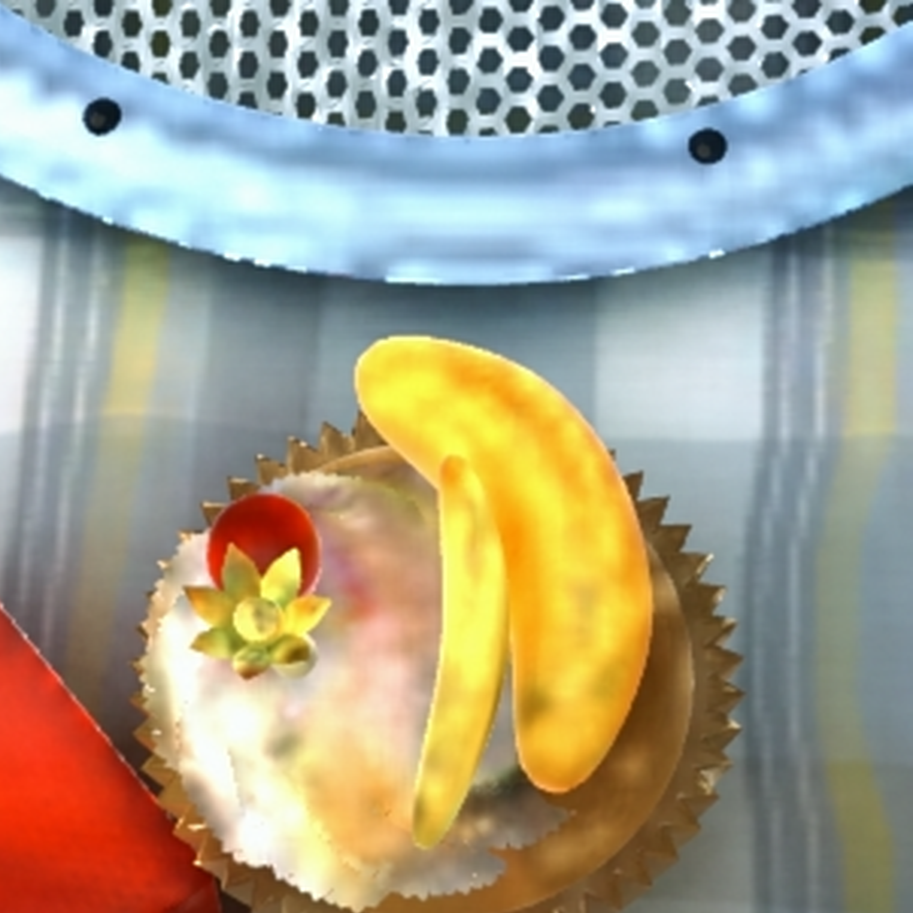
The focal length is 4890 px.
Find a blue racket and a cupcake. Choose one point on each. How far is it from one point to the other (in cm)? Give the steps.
Blue racket: at (210, 159), depth ≈ 58.6 cm
Cupcake: at (429, 759), depth ≈ 50.2 cm
Gap in the image plane ≈ 7.2 cm
Depth gap = 58.6 - 50.2 = 8.4 cm
Straight-line distance = sqrt(gap in the image plane^2 + depth gap^2) = sqrt(7.2^2 + 8.4^2) = 11.1 cm
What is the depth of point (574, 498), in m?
0.508
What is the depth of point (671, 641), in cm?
53.2
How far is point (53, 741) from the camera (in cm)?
54.4
